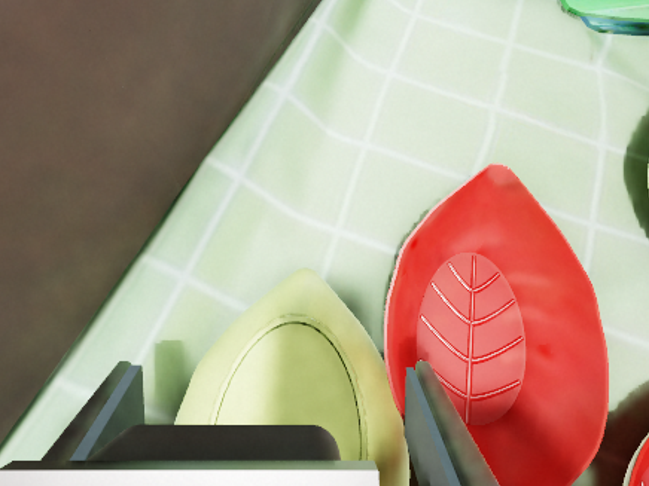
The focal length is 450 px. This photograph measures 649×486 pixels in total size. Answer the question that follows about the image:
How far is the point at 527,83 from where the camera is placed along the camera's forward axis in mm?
213

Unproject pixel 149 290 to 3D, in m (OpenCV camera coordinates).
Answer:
(-0.059, 0.012, 0.154)

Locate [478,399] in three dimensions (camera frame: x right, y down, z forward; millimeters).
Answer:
(52, 49, 176)

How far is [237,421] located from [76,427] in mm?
41

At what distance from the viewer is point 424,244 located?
0.174m

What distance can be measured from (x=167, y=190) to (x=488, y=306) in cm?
13.1

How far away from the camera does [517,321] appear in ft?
0.603

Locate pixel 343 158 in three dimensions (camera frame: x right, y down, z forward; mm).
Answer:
(7, -42, 196)

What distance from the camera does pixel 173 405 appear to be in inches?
6.60

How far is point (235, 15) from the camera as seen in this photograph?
0.145 m

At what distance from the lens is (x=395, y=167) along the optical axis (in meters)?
0.197

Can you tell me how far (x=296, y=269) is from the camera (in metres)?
0.183

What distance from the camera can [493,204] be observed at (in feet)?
0.594

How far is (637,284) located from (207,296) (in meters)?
0.169

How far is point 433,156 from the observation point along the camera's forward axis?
0.200m
